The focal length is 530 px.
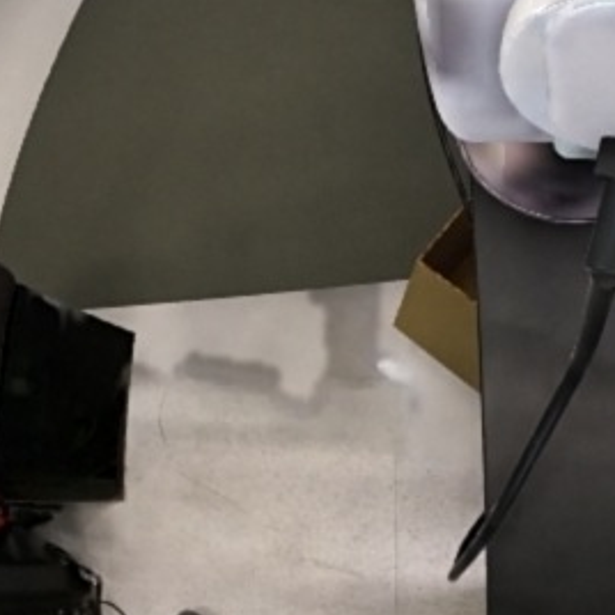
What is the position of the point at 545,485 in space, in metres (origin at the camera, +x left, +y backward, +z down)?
(-0.073, -0.151, 0.060)

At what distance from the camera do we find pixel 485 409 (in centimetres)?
16.6

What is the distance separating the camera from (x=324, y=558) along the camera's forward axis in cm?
84.7

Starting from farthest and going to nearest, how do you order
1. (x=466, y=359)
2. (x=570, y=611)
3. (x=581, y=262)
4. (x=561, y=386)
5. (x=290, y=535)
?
(x=290, y=535)
(x=466, y=359)
(x=581, y=262)
(x=570, y=611)
(x=561, y=386)

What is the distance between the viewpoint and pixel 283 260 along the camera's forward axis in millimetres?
1028

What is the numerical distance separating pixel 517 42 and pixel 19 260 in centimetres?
155.5

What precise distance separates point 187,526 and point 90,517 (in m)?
0.26

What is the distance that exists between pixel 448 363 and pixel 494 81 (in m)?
0.75

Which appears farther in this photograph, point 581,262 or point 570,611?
point 581,262

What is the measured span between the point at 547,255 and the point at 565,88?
0.405ft

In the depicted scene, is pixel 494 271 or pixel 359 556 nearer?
pixel 494 271

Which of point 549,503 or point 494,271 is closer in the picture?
point 549,503

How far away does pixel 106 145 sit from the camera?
1.34 metres

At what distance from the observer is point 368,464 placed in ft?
2.83

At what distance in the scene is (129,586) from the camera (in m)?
0.97

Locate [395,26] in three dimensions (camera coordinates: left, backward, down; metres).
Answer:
(-0.187, -1.103, -0.659)

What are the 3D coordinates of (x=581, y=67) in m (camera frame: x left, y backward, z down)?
(-0.033, -0.054, -0.030)

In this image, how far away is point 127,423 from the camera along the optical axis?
1069mm

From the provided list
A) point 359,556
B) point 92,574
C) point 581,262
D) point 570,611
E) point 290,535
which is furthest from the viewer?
point 92,574

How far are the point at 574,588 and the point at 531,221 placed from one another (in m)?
0.13

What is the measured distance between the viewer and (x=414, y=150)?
3.245 ft

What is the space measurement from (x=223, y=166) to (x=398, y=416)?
26.32 inches

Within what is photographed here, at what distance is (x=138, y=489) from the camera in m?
1.02
